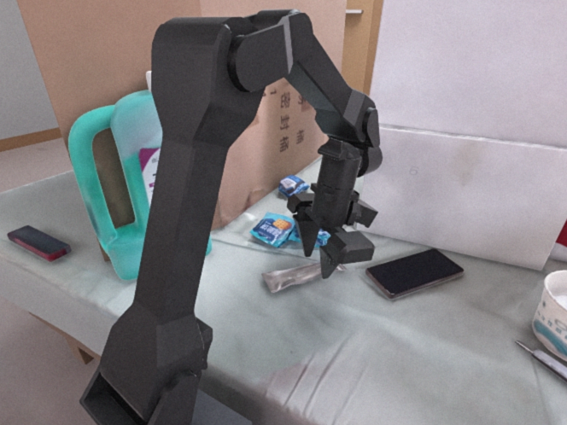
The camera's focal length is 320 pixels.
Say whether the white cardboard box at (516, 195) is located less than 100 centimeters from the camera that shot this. yes
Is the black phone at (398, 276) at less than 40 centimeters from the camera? no
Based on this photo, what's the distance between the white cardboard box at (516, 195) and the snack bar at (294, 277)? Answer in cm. around 40.1 centimeters
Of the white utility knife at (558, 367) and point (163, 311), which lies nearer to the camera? point (163, 311)
